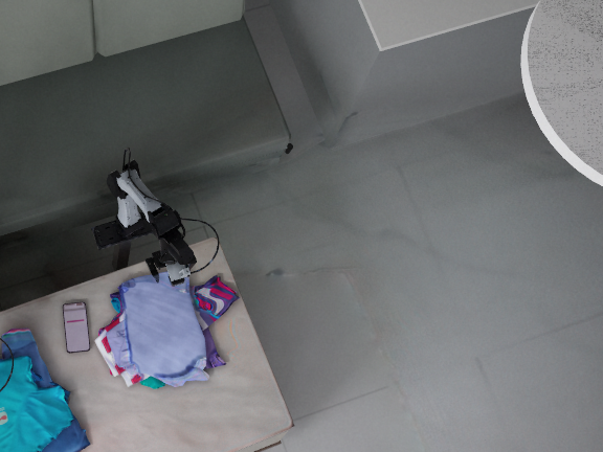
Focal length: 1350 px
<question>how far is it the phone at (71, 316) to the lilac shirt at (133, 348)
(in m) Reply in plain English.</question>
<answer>Around 0.23m, point to point.</answer>
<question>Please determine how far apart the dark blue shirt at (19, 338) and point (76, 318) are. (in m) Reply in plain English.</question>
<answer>Straight line: 0.20m.</answer>
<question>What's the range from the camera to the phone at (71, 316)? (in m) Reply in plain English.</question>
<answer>It's roughly 4.39m from the lens.</answer>
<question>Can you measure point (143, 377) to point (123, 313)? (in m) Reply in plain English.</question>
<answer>Straight line: 0.22m.</answer>
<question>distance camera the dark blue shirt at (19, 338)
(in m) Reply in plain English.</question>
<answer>About 4.31m from the camera.</answer>
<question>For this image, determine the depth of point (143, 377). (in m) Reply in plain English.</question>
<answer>Around 4.36m.</answer>
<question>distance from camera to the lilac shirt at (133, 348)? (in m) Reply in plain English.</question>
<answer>4.37m or so.</answer>
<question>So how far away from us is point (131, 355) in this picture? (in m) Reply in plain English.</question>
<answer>It's roughly 4.36m from the lens.</answer>
